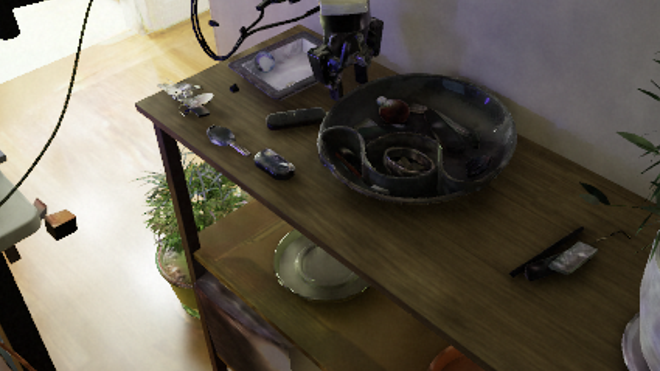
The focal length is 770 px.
Is the dark tray at (438, 93) farther from the camera than the spot at pixel (333, 228)? Yes or no?
Yes.
Is the rectangular shallow tray at (298, 70) farther from the camera than the spot at pixel (497, 201)? Yes or no?
Yes.
Is the spot at pixel (207, 126) farther from the camera than the spot at pixel (142, 232)? Yes or no?
No.
Is the spot at pixel (294, 106) farther from the camera than the spot at pixel (140, 225)? Yes or no?
No.
Is the spot at pixel (371, 270) farther from the camera than the small black remote at (309, 115)? Yes or no?
No.
